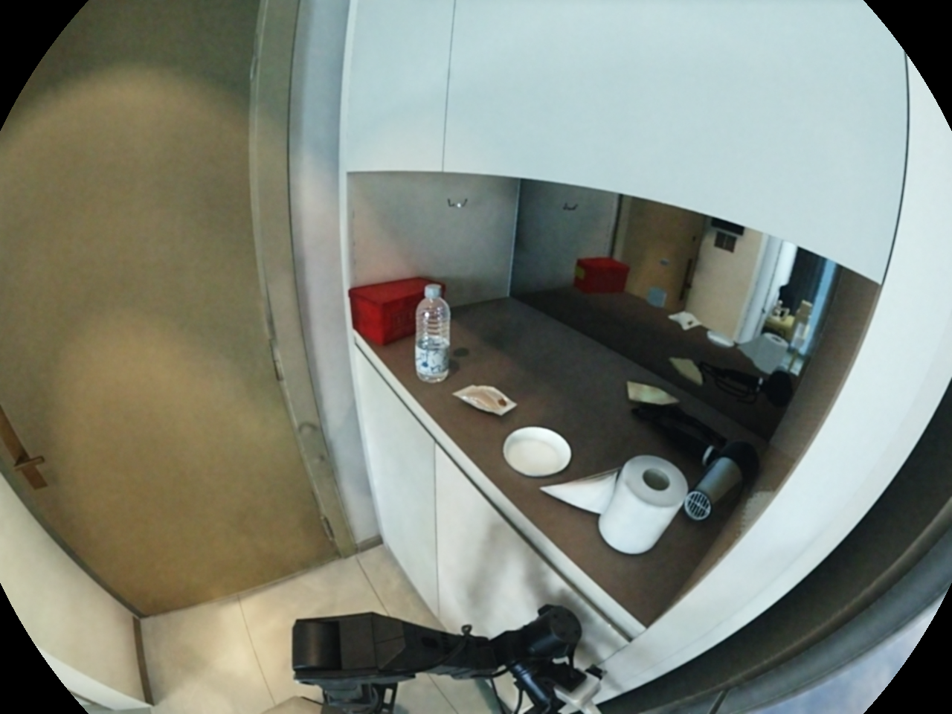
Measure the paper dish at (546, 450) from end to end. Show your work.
Physical size ~ 10.5 cm
Edge pixels: (503, 451), (569, 451)
Size in the image = 569 - 503 = 66 px
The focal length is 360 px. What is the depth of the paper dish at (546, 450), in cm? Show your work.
Distance from the camera = focal length * physical size / size in the image = 360 * 10.5 / 66 = 57.3 cm
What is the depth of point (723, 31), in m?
0.12
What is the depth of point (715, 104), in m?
0.15
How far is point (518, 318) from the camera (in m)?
1.04
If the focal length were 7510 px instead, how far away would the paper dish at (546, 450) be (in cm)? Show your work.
Distance from the camera = focal length * physical size / size in the image = 7510 * 10.5 / 66 = 1194.8 cm
